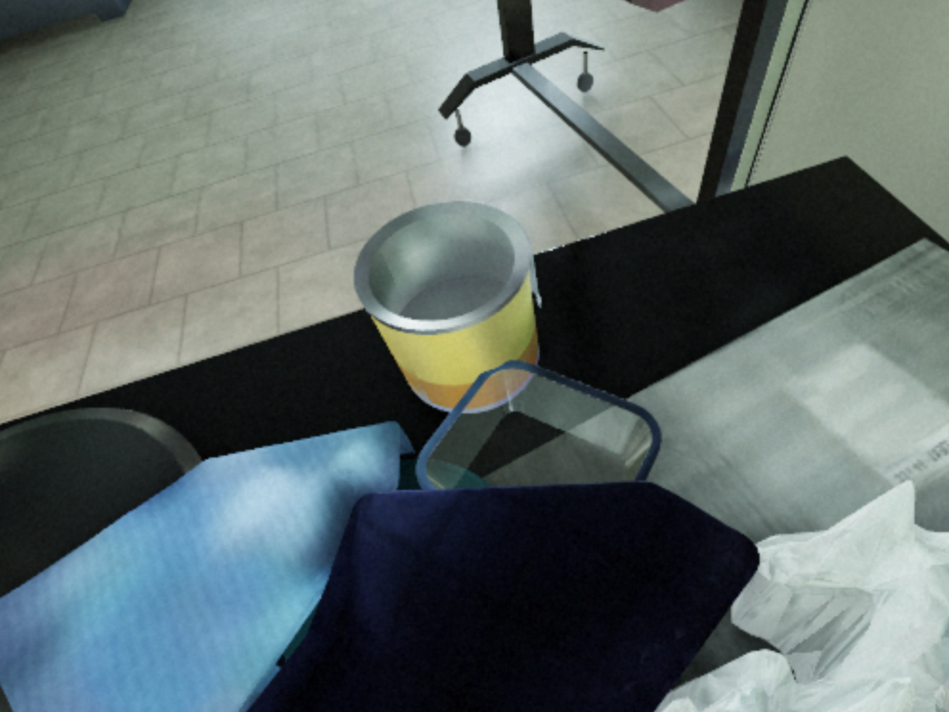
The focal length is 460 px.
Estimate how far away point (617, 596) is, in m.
0.15
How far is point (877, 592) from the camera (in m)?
0.14
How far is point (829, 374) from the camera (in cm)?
21.2
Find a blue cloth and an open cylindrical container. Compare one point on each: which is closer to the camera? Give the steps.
Blue cloth: at (150, 645), depth ≈ 16.5 cm
Open cylindrical container: at (446, 295), depth ≈ 24.4 cm
Depths: 16.5 < 24.4
Closer: blue cloth
